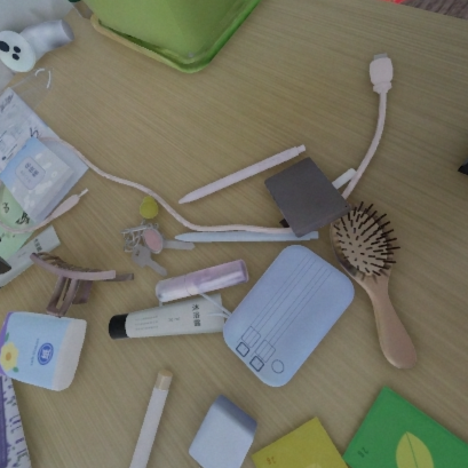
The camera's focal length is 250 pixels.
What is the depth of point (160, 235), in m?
0.277
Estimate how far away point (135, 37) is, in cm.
37.3
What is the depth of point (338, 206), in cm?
21.2
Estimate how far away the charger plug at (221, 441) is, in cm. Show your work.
Physical size ~ 4.0 cm
Opposite edges: (198, 430), (246, 454)
Apparent size = sqrt((246 - 198)**2 + (454 - 430)**2) = 54 px
Distance = focal length * physical size / apparent size = 250 * 4.0 / 54 = 18.5 cm
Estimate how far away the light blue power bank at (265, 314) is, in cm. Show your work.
Physical size ~ 10.8 cm
Opposite edges: (231, 349), (322, 258)
Apparent size = sqrt((322 - 231)**2 + (349 - 258)**2) = 129 px
Distance = focal length * physical size / apparent size = 250 * 10.8 / 129 = 20.9 cm
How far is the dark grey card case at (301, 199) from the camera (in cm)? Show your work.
Physical size ~ 5.1 cm
Opposite edges: (281, 212), (330, 182)
Apparent size = sqrt((330 - 281)**2 + (212 - 182)**2) = 57 px
Distance = focal length * physical size / apparent size = 250 * 5.1 / 57 = 22.4 cm
